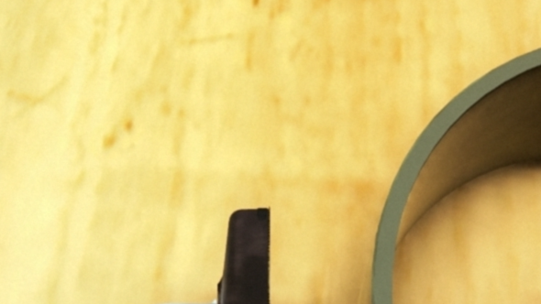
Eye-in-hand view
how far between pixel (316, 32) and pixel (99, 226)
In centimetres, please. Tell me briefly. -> ~7 cm
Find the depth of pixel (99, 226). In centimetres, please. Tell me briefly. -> The camera is 20 cm from pixel (99, 226).
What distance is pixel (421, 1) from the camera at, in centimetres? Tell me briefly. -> Looks like 22 cm.
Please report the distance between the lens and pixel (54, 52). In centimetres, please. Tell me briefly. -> Estimated at 22 cm.
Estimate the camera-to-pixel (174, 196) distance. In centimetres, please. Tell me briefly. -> That's 20 cm.
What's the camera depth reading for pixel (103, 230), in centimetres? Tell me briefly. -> The depth is 20 cm.
